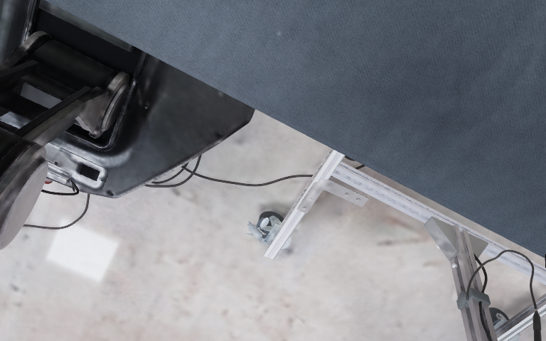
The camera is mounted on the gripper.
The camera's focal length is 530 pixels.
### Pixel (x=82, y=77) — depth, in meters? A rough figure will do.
0.85 m

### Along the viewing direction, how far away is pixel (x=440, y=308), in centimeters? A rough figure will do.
161 cm

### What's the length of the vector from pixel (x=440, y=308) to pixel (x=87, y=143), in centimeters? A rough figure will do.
115 cm

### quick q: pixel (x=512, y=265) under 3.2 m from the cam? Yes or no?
yes

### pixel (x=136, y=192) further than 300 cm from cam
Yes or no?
no

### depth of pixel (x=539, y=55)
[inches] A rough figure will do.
9 in

